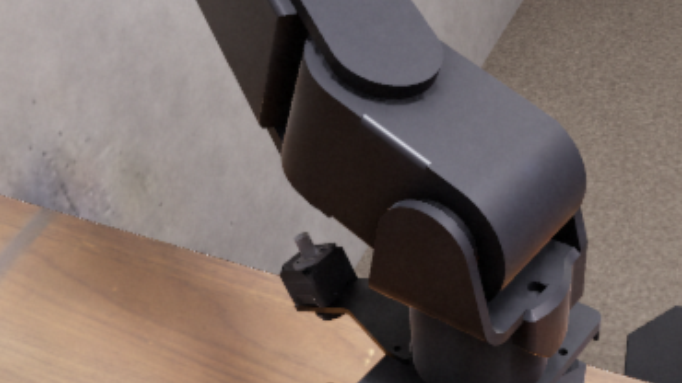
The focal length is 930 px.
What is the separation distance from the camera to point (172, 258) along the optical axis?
0.703 metres

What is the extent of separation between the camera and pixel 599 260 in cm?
174.8

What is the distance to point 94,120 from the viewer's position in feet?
3.631

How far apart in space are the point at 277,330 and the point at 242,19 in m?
0.301

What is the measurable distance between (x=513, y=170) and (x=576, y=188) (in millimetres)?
34

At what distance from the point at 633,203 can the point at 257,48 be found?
1586 millimetres

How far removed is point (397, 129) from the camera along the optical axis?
1.059 feet

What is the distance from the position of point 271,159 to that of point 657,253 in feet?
2.503

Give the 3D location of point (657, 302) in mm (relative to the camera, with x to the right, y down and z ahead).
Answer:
(562, 199, 1656)

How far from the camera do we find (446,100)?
0.338 meters

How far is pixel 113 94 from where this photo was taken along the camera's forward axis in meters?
1.127

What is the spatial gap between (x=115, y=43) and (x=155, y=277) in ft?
1.649

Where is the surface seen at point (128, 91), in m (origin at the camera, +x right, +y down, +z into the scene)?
(-0.263, -0.124, 1.149)

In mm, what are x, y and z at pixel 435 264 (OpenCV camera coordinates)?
(33, 26, 324)

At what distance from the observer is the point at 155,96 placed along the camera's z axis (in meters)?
1.198

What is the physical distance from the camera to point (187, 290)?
67.6 cm

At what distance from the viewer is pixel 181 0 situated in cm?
120.6
